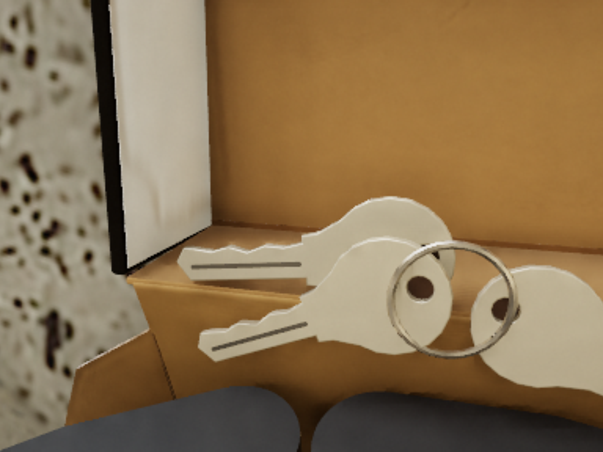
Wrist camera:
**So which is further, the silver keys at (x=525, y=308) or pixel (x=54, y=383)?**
Pixel (x=54, y=383)

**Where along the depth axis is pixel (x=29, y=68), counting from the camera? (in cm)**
15.0 cm

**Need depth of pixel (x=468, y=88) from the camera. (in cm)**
11.8 cm

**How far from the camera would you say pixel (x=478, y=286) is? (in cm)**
10.1 cm

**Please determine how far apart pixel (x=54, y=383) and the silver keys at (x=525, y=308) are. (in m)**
0.151 m

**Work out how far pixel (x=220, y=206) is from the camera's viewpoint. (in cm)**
14.1 cm

